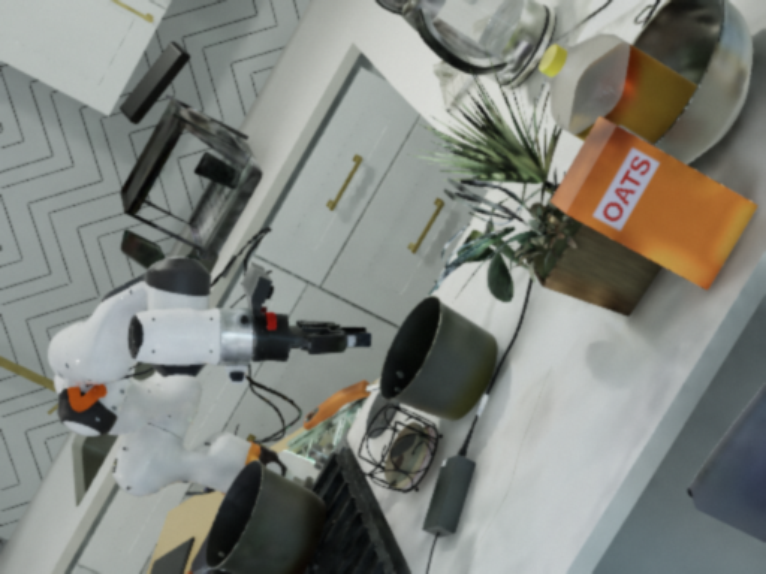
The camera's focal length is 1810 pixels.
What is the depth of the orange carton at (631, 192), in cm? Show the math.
Physical size ≈ 22.3 cm
Endpoints: (574, 160), (732, 249)
Apparent size = √((732 − 574)² + (249 − 160)²) = 181 px
Depth = focal length × physical size / apparent size = 1810 × 22.3 / 181 = 223.0 cm
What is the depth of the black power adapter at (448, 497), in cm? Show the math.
Physical size ≈ 11.8 cm
Endpoints: (437, 536), (461, 455)
Apparent size = √((461 − 437)² + (536 − 455)²) = 84 px
Depth = focal length × physical size / apparent size = 1810 × 11.8 / 84 = 254.3 cm
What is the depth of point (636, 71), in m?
2.30
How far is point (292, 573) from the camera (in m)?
2.89
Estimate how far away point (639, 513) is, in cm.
240.9
